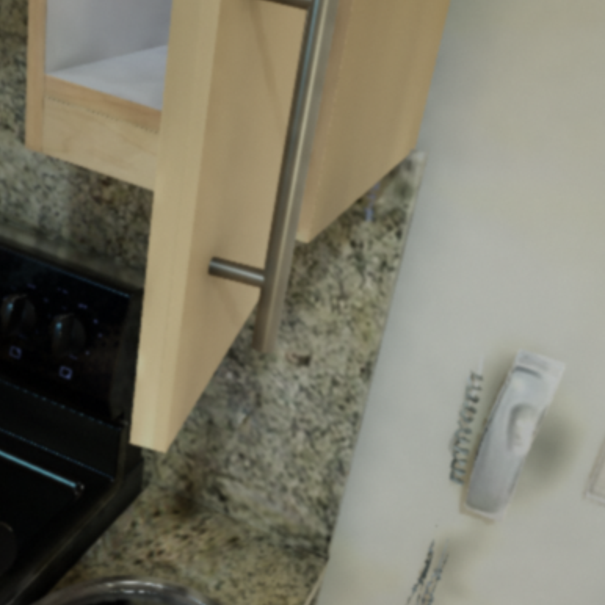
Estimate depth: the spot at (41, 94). roughly 0.660 m
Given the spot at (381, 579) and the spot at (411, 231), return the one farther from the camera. the spot at (381, 579)
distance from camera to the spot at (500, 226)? roughly 0.863 m
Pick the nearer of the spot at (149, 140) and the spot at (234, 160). the spot at (234, 160)
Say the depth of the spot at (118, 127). roughly 0.644 m
